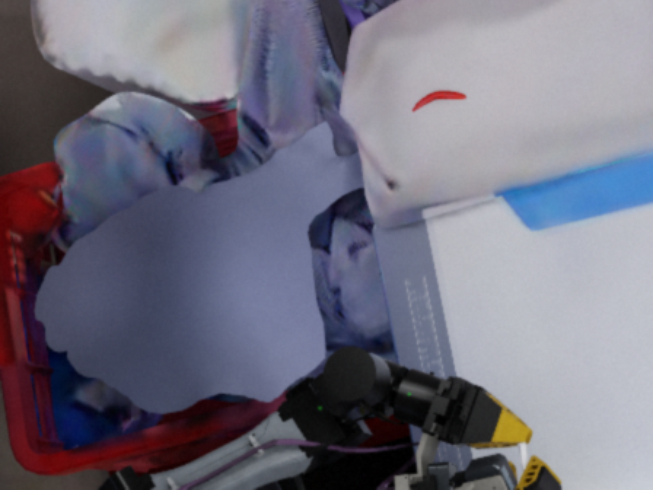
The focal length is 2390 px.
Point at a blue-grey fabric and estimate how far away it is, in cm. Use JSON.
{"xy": [139, 301], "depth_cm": 301.5}
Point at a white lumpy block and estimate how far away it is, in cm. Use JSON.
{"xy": [491, 32], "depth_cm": 289.7}
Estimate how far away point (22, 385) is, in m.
3.080
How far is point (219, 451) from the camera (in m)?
2.478
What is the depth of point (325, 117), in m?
3.015
